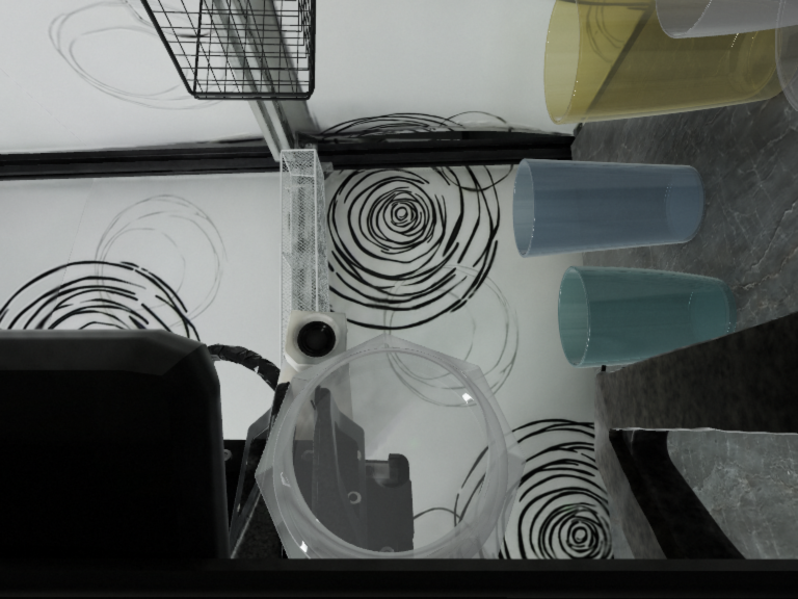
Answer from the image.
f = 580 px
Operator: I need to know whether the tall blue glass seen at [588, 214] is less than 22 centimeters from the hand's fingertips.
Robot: No.
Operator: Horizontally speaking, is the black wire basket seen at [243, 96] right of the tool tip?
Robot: No.
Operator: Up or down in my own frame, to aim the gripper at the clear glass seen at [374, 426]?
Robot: Down.
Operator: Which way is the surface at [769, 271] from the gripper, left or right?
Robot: Right.
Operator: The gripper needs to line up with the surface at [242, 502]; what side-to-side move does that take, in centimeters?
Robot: Left 5.6 centimeters.
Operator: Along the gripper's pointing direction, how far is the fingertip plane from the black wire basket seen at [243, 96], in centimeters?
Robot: Around 33.3 centimeters.
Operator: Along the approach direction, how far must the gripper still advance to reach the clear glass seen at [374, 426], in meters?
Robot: Around 0.037 meters.
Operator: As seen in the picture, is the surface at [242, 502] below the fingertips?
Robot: Yes.
